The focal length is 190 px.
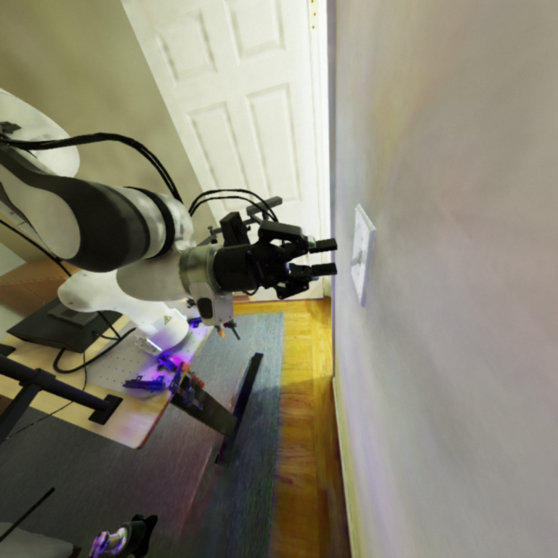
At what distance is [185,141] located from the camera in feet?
3.763

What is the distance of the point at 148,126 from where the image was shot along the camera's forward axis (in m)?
1.223

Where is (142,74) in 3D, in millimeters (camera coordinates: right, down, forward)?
(-782, -1174, 1064)

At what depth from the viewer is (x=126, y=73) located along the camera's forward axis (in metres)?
1.068

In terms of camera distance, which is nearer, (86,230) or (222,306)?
(86,230)

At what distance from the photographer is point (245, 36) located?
852mm

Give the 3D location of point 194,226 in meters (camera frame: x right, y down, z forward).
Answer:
(-0.767, -0.477, 1.679)

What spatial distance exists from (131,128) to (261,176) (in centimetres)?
93.0

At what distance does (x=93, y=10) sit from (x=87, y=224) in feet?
5.479

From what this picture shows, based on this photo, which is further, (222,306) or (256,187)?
(256,187)

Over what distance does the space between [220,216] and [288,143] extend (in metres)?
0.703

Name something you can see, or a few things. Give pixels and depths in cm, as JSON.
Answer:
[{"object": "light switch", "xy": [361, 272], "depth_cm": 25.9}]

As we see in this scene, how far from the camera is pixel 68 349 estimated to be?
83.8 centimetres

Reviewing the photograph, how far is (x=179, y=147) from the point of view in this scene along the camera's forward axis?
128.3 cm

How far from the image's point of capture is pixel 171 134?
4.069ft

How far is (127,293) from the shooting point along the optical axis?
30.7cm

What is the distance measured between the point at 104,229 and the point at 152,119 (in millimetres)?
1544

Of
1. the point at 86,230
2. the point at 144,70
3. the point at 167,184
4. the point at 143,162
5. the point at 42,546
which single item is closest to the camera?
the point at 86,230
